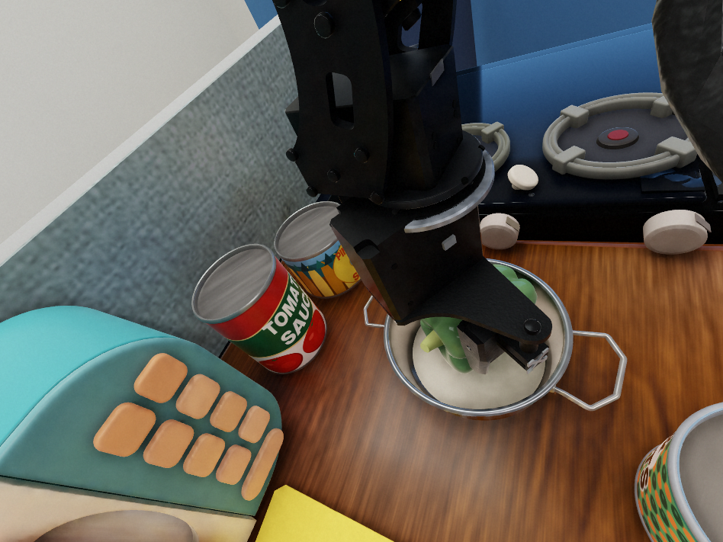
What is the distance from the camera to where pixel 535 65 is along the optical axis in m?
0.359

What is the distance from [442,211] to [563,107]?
0.278 meters

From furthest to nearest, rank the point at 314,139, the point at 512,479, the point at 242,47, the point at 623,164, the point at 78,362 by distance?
the point at 242,47
the point at 623,164
the point at 512,479
the point at 78,362
the point at 314,139

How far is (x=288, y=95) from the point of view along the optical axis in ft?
1.115

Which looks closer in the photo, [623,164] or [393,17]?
[393,17]

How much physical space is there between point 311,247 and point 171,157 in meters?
0.126

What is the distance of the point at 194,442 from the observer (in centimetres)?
15.0

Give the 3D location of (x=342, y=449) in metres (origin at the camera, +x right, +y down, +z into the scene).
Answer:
(-0.013, 0.112, 0.204)

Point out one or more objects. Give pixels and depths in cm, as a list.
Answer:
- pineapple can (337, 279): 26.9 cm
- tomato sauce can (262, 328): 20.7 cm

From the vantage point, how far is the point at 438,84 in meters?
0.087

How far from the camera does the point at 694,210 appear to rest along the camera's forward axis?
0.663 feet

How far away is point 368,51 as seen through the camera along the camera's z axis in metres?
0.066

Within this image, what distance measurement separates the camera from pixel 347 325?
0.262 m

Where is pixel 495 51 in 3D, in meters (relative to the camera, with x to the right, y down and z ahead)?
(0.418, -0.695, 1.052)

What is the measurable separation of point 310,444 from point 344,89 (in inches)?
8.13

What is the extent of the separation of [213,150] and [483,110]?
0.267 meters

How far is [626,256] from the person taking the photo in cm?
22.0

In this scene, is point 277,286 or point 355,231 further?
point 277,286
